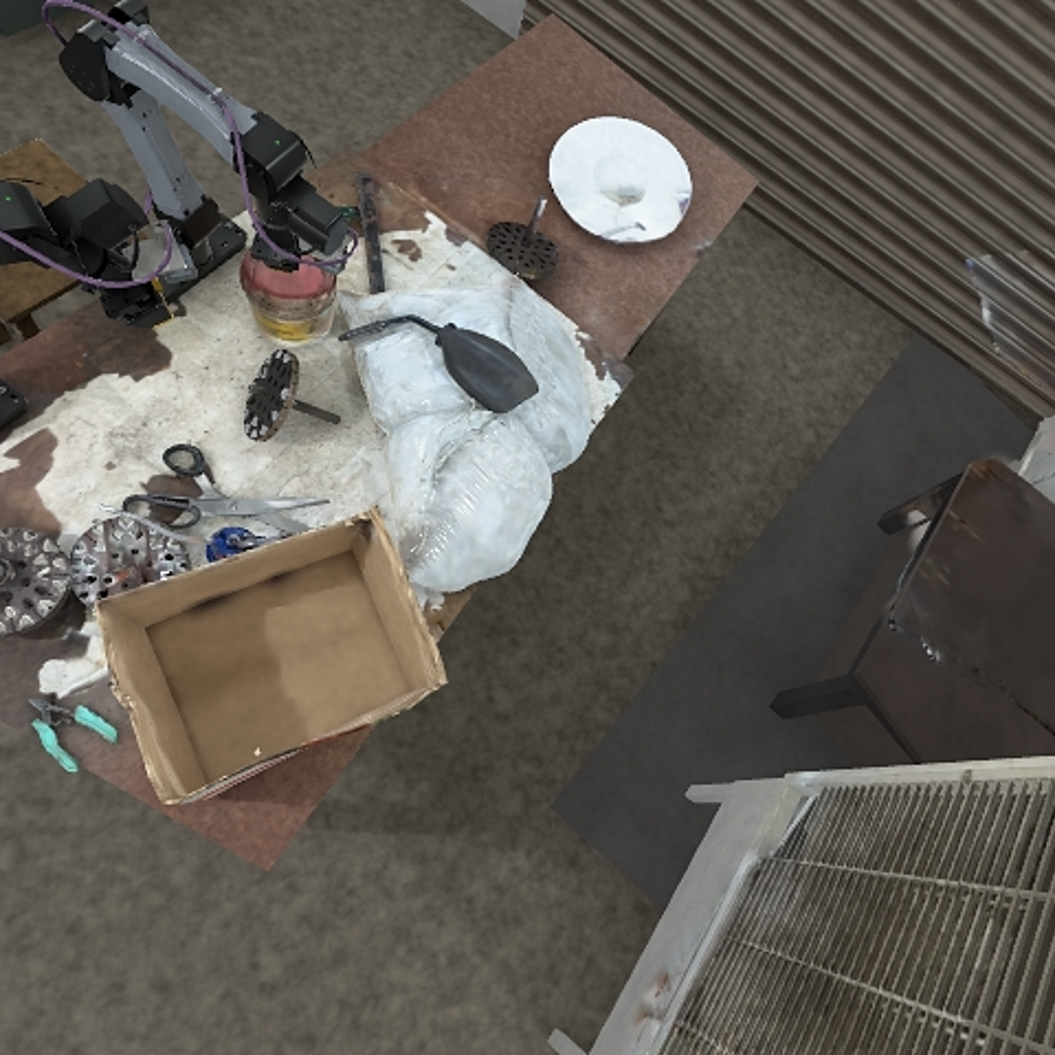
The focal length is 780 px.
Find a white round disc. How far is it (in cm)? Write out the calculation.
Position in the image: (623, 157)
Endpoints: (554, 147), (685, 213)
Apparent span = √((685 - 554)² + (213 - 147)²) = 147 px
Actual span ≈ 32.8 cm
Depth = focal length · actual span / apparent span = 780 · 32.8 / 147 = 174.0 cm
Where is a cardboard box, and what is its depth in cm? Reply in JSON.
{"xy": [201, 695], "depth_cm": 116.7}
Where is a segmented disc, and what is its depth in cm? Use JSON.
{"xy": [267, 390], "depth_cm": 127.1}
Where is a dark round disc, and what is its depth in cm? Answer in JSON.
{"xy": [522, 242], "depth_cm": 161.4}
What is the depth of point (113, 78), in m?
1.020
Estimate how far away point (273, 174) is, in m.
1.018
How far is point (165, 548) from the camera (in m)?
1.170
